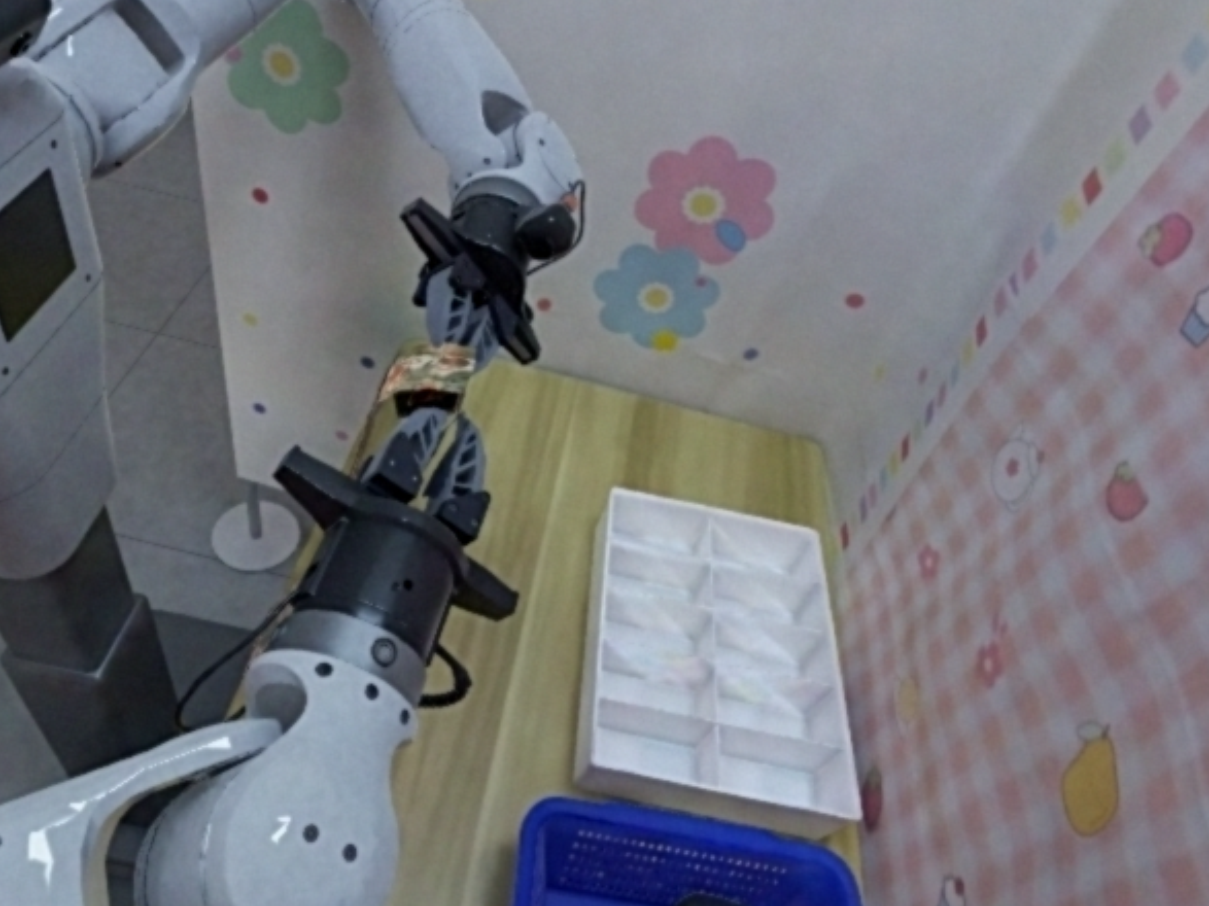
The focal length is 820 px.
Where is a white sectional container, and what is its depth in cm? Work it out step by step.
Pixel: (750, 694)
Opposite edges: (716, 817), (742, 515)
Size in the image = sqrt((742 - 716)^2 + (817 - 515)^2) = 303 px
Real size ≈ 32.9 cm
Distance from the camera = focal length * real size / size in the image = 820 * 32.9 / 303 = 89.0 cm
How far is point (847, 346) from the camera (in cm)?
103.0
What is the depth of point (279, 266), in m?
1.150
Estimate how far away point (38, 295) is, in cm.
56.3
